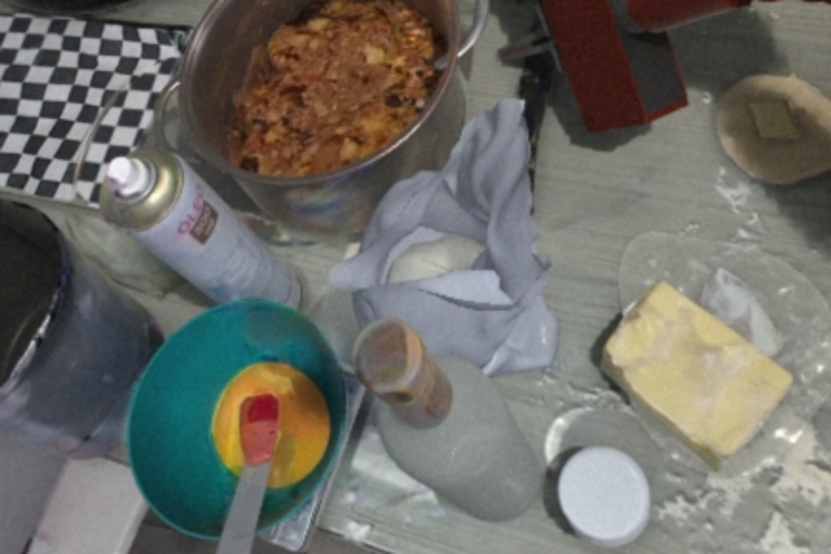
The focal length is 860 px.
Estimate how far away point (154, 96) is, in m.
0.874
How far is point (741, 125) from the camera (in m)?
0.700
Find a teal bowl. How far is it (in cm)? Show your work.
Location: (169, 420)
Edges: (149, 507), (323, 333)
Apparent size = sqrt((323 - 149)^2 + (507 - 333)^2) = 246 px
Physical size: about 16.7 cm
Depth = focal length * physical size / apparent size = 860 * 16.7 / 246 = 58.4 cm
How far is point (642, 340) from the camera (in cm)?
61.0
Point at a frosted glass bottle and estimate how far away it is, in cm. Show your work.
Location: (502, 482)
Edges: (421, 482), (507, 406)
Apparent size = sqrt((507 - 421)^2 + (482 - 406)^2) = 115 px
Physical size: about 6.0 cm
Depth = focal length * physical size / apparent size = 860 * 6.0 / 115 = 44.9 cm
